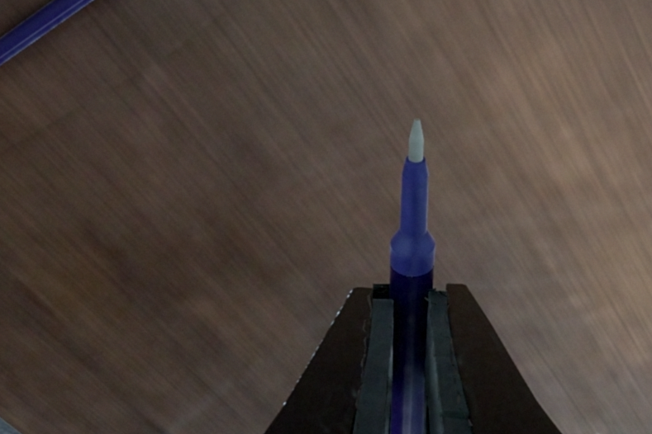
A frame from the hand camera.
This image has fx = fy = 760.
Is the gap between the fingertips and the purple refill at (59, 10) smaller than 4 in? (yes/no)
no
